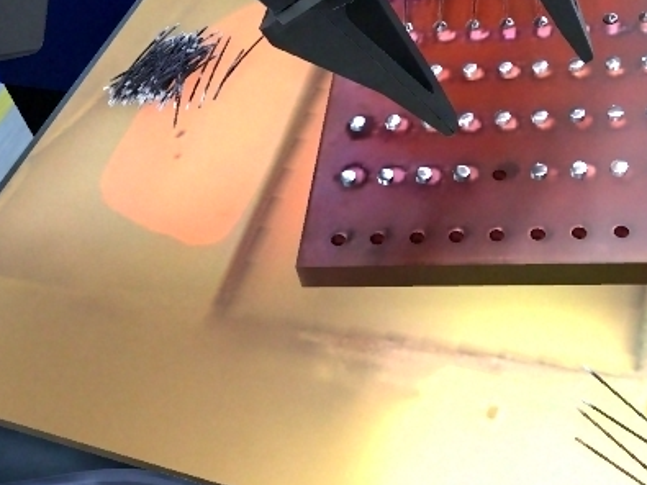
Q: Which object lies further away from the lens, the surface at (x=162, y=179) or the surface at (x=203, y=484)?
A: surface at (x=162, y=179)
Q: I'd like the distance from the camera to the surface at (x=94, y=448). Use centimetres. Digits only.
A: 37.8
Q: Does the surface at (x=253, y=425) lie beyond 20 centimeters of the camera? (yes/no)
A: Yes
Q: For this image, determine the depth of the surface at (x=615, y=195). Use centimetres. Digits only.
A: 35.7
